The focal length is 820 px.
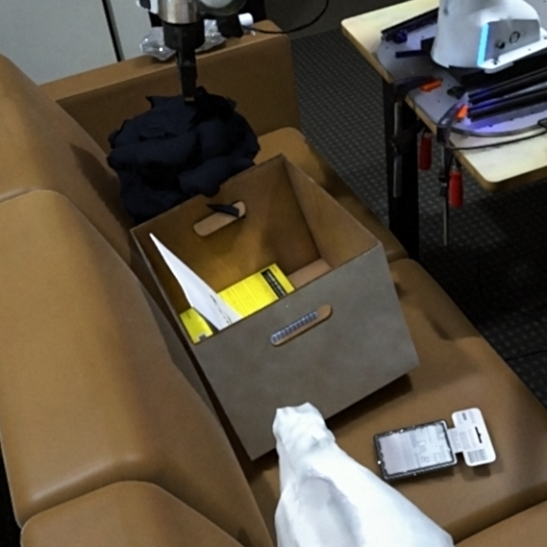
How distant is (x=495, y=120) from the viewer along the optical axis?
141.3 cm

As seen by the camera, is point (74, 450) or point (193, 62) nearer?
point (74, 450)

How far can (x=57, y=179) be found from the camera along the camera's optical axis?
134.9cm

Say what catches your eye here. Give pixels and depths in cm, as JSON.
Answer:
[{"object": "cardboard box", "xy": [348, 274], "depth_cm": 120.0}, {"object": "dark jersey", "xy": [157, 149], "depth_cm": 148.3}, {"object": "blister pack", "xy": [405, 444], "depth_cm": 128.9}]

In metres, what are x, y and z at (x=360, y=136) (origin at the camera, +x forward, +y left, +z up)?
(2.855, -0.303, 0.482)

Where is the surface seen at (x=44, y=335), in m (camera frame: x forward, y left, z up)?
(1.011, 0.280, -0.076)

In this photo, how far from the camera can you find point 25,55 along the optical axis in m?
2.986

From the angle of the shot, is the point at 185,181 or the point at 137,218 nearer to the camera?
the point at 185,181

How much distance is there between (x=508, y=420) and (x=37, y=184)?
2.744 ft

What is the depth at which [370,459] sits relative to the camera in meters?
1.304

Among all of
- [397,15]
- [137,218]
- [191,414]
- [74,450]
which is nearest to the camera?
[74,450]

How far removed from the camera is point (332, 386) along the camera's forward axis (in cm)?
129.2

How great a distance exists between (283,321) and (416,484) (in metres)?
0.332

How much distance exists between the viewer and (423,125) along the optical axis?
1570 millimetres

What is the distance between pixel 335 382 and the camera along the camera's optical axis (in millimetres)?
1290

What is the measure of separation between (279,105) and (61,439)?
1.331 meters

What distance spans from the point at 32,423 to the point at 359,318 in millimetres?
529

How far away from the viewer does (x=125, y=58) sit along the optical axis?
10.167 ft
